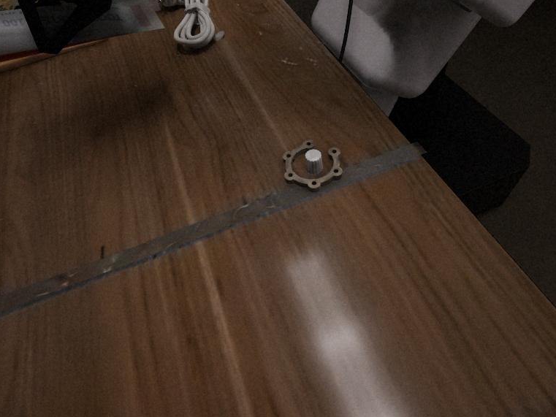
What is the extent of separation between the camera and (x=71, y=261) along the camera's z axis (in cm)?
31.0

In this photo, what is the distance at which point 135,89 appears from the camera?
0.44 meters

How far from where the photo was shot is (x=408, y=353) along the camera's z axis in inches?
9.29

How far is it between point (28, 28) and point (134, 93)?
0.14 meters

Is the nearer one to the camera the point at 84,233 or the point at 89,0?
the point at 89,0

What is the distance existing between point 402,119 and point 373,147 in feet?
2.68

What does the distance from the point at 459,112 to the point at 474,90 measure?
52.4 centimetres

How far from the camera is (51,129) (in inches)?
16.44

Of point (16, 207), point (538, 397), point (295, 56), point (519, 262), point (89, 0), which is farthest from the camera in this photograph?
point (519, 262)

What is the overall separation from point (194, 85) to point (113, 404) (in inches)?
13.54

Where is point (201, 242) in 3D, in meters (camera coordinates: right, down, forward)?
(-0.067, 0.030, 0.304)

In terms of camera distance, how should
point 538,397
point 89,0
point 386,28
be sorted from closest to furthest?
point 538,397
point 89,0
point 386,28

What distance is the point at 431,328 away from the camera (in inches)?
9.57

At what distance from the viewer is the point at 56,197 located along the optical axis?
1.165 ft

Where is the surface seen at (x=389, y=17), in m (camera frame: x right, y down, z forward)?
(0.220, -0.378, 0.691)

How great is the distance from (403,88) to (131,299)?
2.405ft

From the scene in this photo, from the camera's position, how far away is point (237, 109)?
1.302ft

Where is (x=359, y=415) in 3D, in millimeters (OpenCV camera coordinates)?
(51, 130, 220)

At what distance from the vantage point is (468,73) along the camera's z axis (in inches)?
65.56

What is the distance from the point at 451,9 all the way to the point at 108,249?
0.74 metres

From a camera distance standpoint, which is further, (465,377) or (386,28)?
(386,28)

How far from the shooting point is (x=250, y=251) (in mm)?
294

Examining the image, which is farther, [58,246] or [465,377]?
[58,246]
